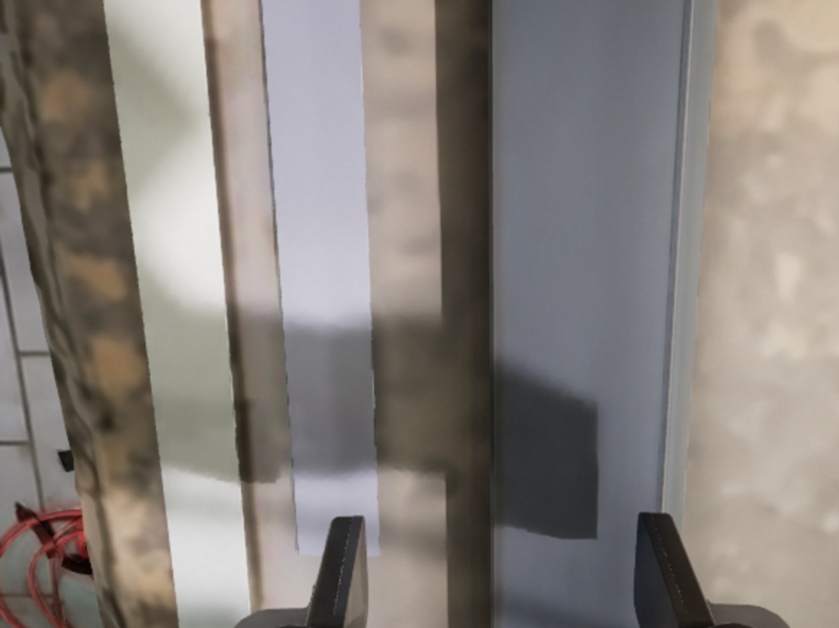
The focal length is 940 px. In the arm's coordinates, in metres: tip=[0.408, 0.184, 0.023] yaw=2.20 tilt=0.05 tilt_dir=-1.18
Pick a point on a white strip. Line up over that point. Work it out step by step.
White strip: pixel (332, 108)
Going straight down, the gripper lands at: (501, 507)
Error right in the image ≈ -0.036 m
Error up in the image ≈ 0.083 m
Image right, in the arm's axes = (cos(yaw), sin(yaw)) = (cos(2.20), sin(2.20)) = (-0.589, 0.808)
Image up, in the arm's axes = (-sin(yaw), cos(yaw)) = (-0.808, -0.589)
Move = error right × image right + error up × image up = -0.036 × (-0.589, 0.808) + 0.083 × (-0.808, -0.589) = (-0.046, -0.078) m
Target = tip + move = (0.408, 0.184) + (-0.046, -0.078) = (0.362, 0.106) m
Distance to move = √((-0.046)² + (-0.078)²) = 0.091 m
Lined up already (within 0.02 m)? 0.091 ≥ 0.02, so no
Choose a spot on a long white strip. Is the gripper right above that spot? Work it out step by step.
Long white strip: pixel (181, 373)
Going straight down, the gripper lands at: (501, 507)
Error right in the image ≈ -0.074 m
Error up in the image ≈ 0.024 m
Image right, in the arm's axes = (cos(yaw), sin(yaw)) = (cos(2.20), sin(2.20)) = (-0.589, 0.808)
Image up, in the arm's axes = (-sin(yaw), cos(yaw)) = (-0.808, -0.589)
Move = error right × image right + error up × image up = -0.074 × (-0.589, 0.808) + 0.024 × (-0.808, -0.589) = (0.024, -0.074) m
Target = tip + move = (0.408, 0.184) + (0.024, -0.074) = (0.432, 0.110) m
Distance to move = √(0.024² + (-0.074)²) = 0.078 m
Lined up (within 0.02 m)? 0.078 ≥ 0.02, so no
